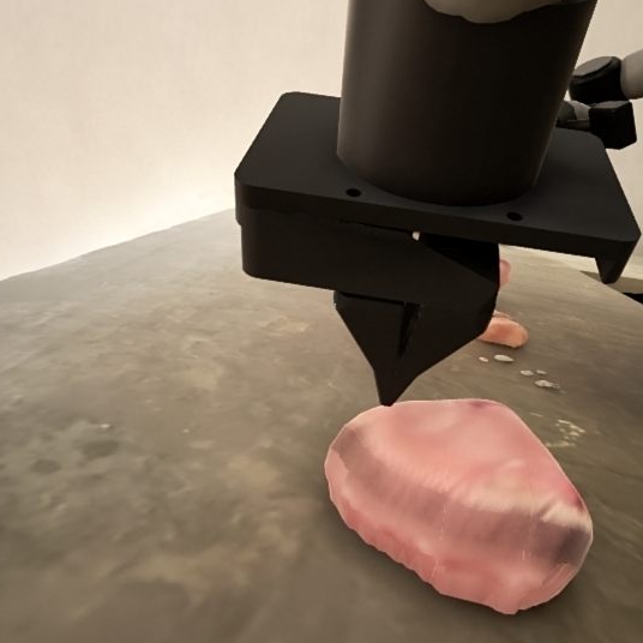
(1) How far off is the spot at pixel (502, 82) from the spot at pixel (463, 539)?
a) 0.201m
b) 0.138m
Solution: b) 0.138m
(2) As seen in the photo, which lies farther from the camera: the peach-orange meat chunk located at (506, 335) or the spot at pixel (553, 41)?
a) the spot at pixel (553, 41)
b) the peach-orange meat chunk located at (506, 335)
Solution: b) the peach-orange meat chunk located at (506, 335)
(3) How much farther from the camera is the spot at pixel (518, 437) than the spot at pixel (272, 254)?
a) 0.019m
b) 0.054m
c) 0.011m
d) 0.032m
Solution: b) 0.054m
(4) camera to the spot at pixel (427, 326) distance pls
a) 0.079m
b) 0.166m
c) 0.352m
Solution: b) 0.166m
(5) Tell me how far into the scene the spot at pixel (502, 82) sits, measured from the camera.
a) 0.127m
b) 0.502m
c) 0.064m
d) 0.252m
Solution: a) 0.127m
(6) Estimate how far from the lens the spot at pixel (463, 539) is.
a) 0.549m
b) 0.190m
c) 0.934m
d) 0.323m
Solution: b) 0.190m
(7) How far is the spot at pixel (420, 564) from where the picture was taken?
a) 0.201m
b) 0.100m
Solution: a) 0.201m
